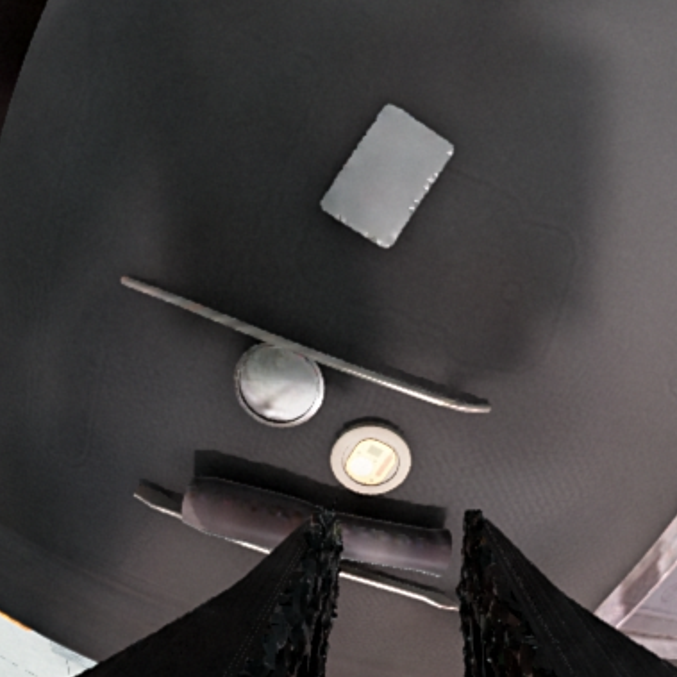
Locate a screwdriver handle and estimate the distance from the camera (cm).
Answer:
(265, 508), 12.8 cm

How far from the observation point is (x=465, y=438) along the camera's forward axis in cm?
13.1

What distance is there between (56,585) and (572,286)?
0.692 ft

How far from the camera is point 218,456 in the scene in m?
0.14

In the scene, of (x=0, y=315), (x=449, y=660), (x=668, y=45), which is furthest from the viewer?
(x=449, y=660)

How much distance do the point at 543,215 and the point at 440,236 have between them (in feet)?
0.09

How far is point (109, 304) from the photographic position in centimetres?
12.8

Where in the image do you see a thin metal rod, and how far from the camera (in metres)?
[224,320], 0.122 metres

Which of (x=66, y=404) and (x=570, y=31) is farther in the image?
(x=66, y=404)

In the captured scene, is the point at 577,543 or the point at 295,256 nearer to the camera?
the point at 295,256

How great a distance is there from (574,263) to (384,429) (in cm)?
6.6

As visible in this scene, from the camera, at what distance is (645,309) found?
116mm

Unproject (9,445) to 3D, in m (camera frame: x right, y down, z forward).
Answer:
(-0.119, 0.036, 0.147)

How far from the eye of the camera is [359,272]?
0.12 meters

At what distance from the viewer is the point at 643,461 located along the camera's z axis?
0.13 metres

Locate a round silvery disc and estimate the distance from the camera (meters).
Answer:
(270, 383), 0.129 meters

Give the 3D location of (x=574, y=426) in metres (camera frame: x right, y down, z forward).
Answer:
(0.067, 0.025, 0.128)

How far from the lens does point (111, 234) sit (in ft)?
0.40

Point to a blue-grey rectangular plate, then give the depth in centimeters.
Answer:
(379,175), 11.0 centimeters

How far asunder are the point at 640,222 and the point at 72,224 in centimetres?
15.3

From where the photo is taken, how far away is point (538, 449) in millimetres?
131
